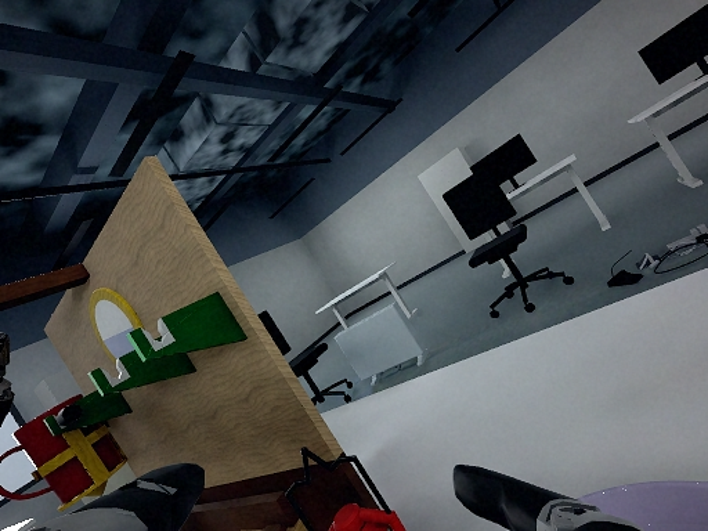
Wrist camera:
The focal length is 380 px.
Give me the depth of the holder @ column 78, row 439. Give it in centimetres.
42.4 cm.
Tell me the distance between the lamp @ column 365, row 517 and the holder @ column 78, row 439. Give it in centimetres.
36.6 cm.
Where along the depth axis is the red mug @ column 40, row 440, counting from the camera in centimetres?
41.3 cm.
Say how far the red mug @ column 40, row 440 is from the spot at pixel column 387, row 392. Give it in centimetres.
48.5 cm.
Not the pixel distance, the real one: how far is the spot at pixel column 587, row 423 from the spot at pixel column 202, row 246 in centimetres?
35.1 cm.
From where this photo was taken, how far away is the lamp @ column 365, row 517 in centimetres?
23.9 cm.
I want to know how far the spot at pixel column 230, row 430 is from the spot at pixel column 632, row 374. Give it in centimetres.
37.7 cm.
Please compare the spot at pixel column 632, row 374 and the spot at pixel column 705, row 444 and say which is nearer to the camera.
The spot at pixel column 705, row 444.
